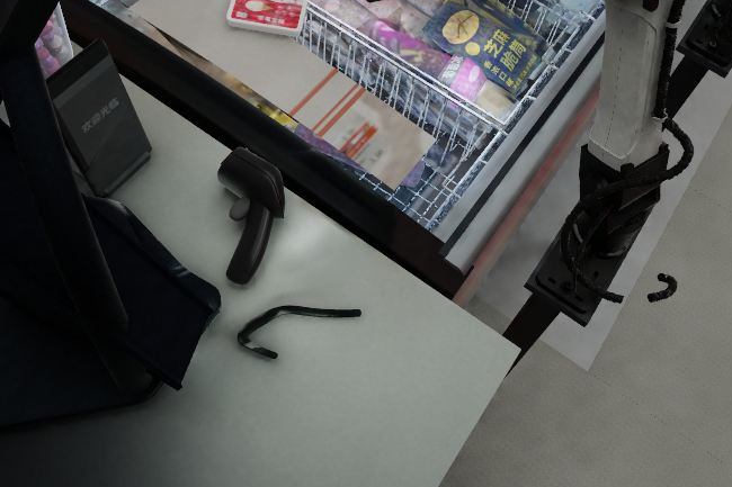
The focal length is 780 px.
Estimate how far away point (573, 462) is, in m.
1.593
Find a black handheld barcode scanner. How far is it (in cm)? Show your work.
Pixel: (265, 192)
Edges: (248, 149), (257, 267)
Apparent span = √((257 − 248)² + (267 − 149)²) = 118 px
Real span ≈ 12.5 cm
Distance = focal length × real span / apparent span = 780 × 12.5 / 118 = 82.6 cm
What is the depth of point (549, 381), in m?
1.676
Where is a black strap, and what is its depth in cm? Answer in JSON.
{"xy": [242, 335], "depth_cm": 78.7}
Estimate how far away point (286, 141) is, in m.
0.934
